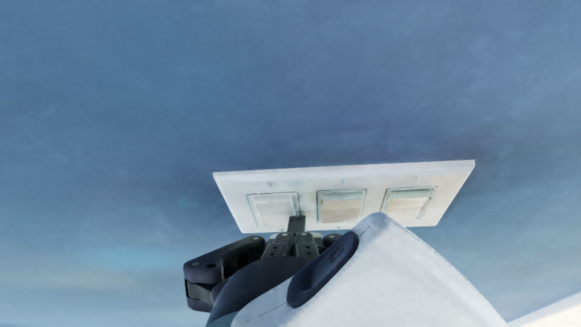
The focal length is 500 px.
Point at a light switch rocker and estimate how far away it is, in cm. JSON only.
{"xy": [264, 205], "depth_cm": 33.7}
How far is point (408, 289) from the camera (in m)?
0.154
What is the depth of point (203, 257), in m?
0.298
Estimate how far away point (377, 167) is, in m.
0.308
